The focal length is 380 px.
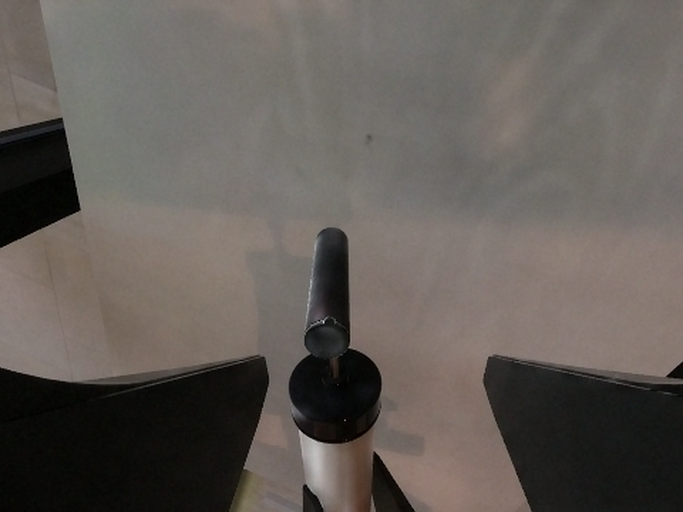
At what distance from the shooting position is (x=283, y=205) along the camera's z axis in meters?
0.23

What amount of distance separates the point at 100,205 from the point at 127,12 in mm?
134

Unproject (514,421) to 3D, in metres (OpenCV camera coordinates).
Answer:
(0.044, 0.042, 0.095)

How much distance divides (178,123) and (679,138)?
25.1 cm

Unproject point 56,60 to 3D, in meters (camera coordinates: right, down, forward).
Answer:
(-0.164, -0.113, 0.232)

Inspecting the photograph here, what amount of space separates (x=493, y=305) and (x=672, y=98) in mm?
129

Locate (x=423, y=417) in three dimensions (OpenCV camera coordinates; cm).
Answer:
(6.5, 12.7, 29.6)

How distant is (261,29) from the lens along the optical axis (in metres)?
0.19

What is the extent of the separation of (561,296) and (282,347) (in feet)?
0.66

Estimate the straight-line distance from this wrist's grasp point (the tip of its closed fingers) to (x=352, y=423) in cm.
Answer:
4.0

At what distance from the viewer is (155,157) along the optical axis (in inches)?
9.69

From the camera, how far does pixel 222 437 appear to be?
0.09m

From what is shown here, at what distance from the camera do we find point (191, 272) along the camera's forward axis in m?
0.29

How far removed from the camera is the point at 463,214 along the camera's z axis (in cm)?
20.2

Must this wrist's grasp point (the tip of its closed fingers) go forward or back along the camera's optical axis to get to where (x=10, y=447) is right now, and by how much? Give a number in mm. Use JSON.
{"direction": "back", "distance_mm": 81}

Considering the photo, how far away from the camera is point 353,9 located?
0.17 metres

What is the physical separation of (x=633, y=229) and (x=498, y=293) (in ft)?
0.24

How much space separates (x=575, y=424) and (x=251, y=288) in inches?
9.35

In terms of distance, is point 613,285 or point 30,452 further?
point 613,285

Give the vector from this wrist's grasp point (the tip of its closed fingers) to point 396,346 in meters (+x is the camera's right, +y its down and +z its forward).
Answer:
(0.028, 0.029, 0.148)

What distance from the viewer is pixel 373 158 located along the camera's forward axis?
202 millimetres

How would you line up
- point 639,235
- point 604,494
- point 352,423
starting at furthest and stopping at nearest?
1. point 639,235
2. point 352,423
3. point 604,494

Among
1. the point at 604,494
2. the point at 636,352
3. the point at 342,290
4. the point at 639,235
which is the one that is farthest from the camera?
the point at 636,352

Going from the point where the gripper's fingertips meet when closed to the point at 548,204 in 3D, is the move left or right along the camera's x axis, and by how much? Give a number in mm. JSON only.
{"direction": "right", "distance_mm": 93}

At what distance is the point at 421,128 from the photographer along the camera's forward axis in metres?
0.19

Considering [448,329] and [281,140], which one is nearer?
[281,140]
